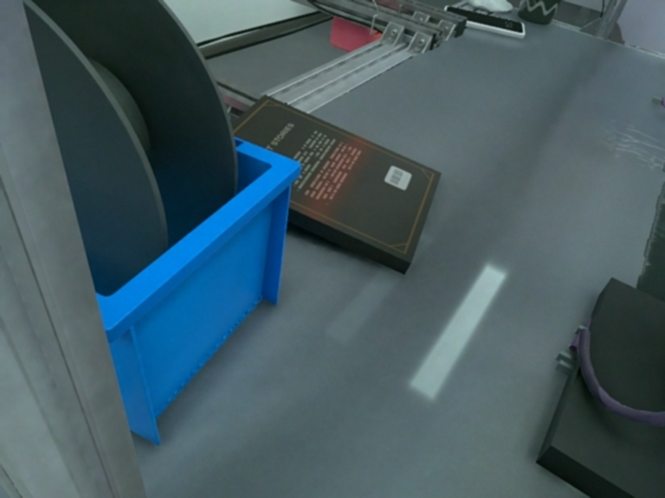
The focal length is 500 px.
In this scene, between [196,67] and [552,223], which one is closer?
[196,67]

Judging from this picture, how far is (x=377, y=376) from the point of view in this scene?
32.5 cm

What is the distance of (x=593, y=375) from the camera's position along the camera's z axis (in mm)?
311

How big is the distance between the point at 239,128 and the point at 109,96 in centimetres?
25.0

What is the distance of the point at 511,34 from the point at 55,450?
98.7 centimetres

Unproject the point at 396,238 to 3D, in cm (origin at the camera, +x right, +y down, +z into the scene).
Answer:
(5.2, -0.9, 40.7)

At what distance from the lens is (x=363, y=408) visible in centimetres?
30.6

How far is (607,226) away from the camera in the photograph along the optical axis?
496 mm

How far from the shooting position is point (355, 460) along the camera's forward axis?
28.1 centimetres

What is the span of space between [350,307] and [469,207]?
188mm

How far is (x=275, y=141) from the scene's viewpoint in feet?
1.493

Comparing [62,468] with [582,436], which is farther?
[582,436]

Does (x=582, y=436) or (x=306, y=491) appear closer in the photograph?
(x=306, y=491)

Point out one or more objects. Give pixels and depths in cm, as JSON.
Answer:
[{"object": "phone", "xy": [477, 21], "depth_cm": 93.3}]

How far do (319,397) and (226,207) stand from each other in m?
0.132

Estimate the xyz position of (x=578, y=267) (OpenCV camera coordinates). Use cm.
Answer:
(21.6, 1.6, 44.0)

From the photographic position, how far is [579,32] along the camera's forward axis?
1.029 m

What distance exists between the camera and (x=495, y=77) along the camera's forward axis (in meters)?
0.759
